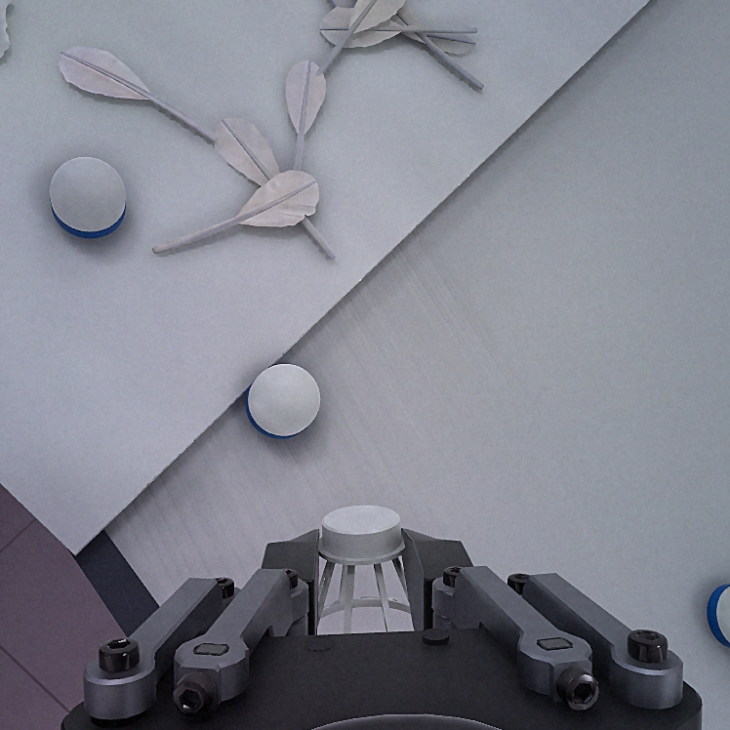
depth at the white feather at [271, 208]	32.1 cm
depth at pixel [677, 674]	11.5 cm
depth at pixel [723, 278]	39.2 cm
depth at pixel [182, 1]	33.9 cm
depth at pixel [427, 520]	31.5 cm
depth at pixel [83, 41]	32.1 cm
